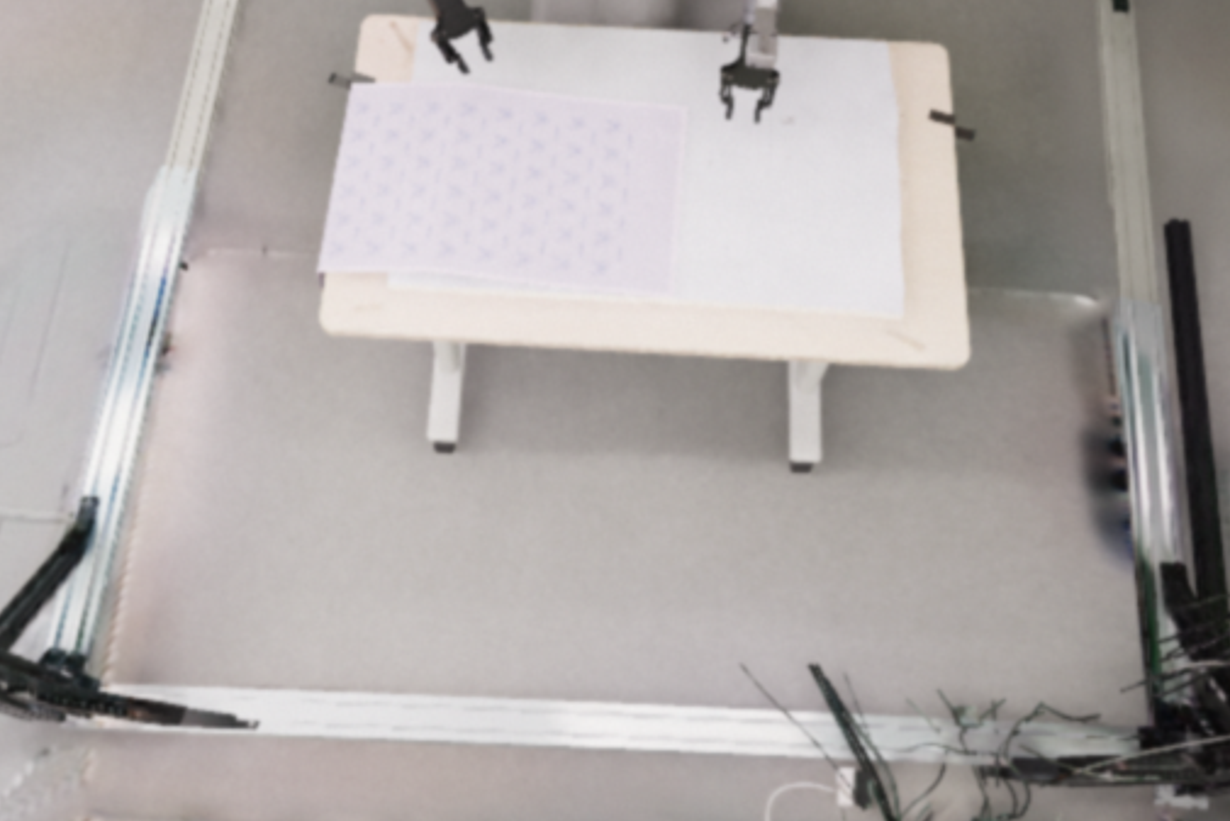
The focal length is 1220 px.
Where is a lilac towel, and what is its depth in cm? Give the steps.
Position in the image: (405, 142)
Edges: (331, 188), (681, 190)
Apparent span = √((681 − 331)² + (190 − 188)²) = 350 px
Real span ≈ 56.0 cm
Distance = focal length × real span ÷ apparent span = 1220 × 56.0 ÷ 350 = 195.2 cm
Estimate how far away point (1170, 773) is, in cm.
202.9
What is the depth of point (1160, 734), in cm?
218.5
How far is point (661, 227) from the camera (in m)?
1.915
